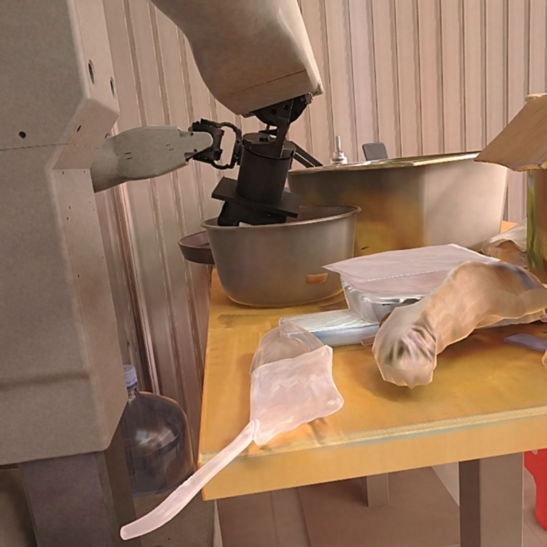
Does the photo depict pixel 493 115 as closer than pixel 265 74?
No

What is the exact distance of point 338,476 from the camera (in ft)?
0.976

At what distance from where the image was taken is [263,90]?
0.454 m

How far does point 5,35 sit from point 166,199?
0.875 m

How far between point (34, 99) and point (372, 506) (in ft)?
4.030

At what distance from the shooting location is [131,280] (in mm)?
1356

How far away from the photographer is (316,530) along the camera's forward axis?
1256mm

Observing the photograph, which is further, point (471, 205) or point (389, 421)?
point (471, 205)

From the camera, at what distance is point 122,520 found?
30.94 inches

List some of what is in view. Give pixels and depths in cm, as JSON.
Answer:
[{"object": "plastic bag", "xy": [277, 384], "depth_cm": 32.6}]

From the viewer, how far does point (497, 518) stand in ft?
2.115

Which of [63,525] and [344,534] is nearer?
[63,525]

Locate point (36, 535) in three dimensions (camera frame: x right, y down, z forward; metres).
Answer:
(-0.354, 0.392, 0.747)

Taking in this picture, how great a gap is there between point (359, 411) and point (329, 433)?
0.032 m

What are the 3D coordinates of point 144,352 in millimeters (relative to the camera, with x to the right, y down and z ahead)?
(-362, 221, 1405)

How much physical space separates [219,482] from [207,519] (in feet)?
2.631

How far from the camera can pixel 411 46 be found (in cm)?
141.3

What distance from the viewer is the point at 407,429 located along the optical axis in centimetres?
29.9
